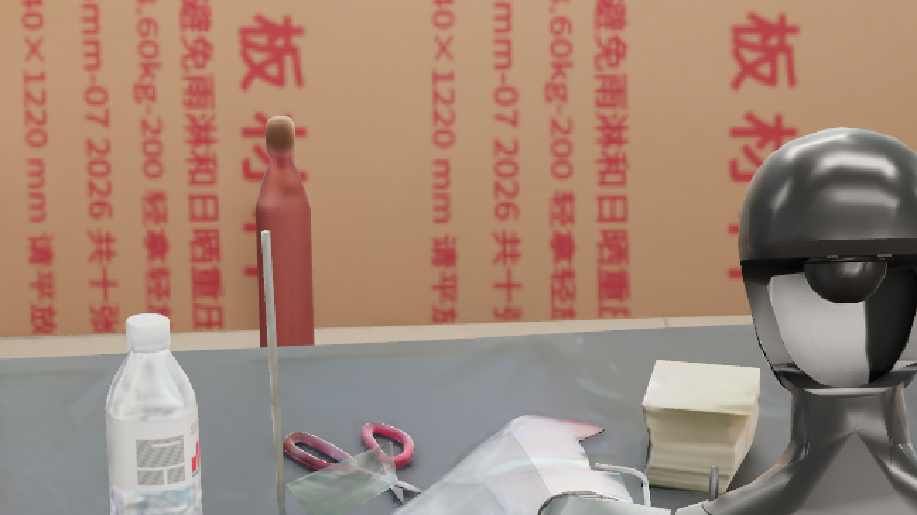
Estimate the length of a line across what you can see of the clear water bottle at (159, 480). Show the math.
Physical size ≈ 6.6 cm
Opposite edges: (109, 483), (200, 478)
Size in pixels = √((200 - 109)² + (483 - 478)²) = 91 px
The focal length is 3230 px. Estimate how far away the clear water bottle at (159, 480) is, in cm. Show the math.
Depth = focal length × physical size / size in pixels = 3230 × 6.6 / 91 = 234.3 cm
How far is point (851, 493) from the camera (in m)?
1.644
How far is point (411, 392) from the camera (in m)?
2.815
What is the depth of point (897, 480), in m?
1.646
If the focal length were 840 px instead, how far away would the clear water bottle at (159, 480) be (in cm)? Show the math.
Depth = focal length × physical size / size in pixels = 840 × 6.6 / 91 = 60.9 cm
